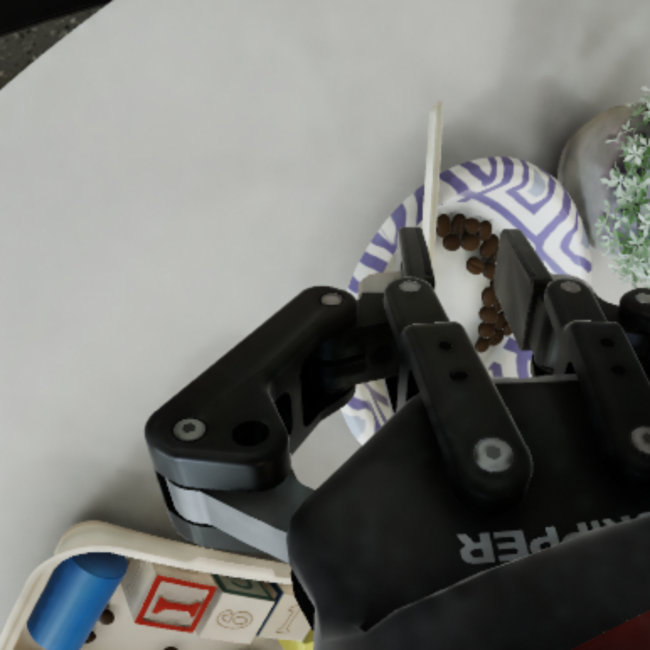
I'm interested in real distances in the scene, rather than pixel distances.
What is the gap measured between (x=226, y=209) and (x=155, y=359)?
66 mm

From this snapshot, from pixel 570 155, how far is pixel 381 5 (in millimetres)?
128

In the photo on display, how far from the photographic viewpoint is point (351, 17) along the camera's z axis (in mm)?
196

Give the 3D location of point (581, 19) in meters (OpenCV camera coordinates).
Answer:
(0.143, -0.167, 0.247)

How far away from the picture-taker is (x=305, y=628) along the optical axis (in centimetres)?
25.9

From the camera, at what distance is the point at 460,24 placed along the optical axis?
21.8 centimetres

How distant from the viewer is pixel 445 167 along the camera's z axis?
24.1 cm

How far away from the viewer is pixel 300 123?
0.205 metres

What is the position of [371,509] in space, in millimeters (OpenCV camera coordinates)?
(6, 26, 75)

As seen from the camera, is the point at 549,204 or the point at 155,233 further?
the point at 549,204

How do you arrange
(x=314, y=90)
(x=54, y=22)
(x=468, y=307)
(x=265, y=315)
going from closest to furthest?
(x=314, y=90), (x=265, y=315), (x=468, y=307), (x=54, y=22)

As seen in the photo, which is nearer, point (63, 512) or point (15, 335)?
point (15, 335)

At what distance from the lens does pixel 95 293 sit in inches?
7.63

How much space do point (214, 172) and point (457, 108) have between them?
117 millimetres

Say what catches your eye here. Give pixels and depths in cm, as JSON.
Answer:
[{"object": "white spoon", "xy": [428, 216], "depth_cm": 18.9}, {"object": "green potted plant", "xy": [649, 182], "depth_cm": 20.0}]

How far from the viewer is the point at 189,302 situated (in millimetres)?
211

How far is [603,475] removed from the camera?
0.077 m

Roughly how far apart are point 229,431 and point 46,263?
13.5 cm
